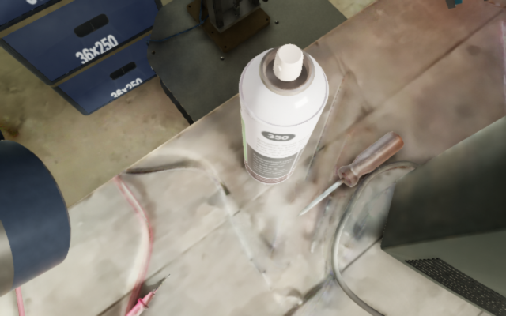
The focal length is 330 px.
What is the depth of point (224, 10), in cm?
88.2
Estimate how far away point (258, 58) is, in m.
0.191
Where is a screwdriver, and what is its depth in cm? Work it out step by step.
Location: (375, 153)
Edge pixels: (297, 216), (400, 135)
Size in pixels = sqrt((400 - 297)^2 + (216 - 135)^2) = 131 px
Actual size ≈ 13.4 cm
Distance = focal length * actual size / size in pixels = 330 * 13.4 / 131 = 33.8 cm
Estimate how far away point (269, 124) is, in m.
0.192
